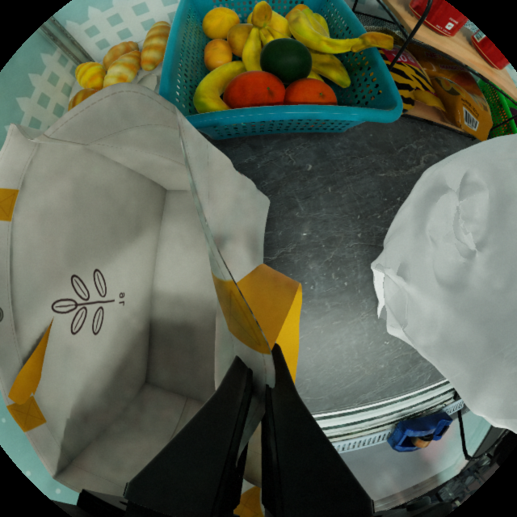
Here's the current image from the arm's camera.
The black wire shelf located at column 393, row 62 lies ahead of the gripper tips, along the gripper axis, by eighteen centimetres.
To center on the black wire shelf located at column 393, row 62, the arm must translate right.
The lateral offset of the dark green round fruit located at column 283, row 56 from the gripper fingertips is two centimetres right.
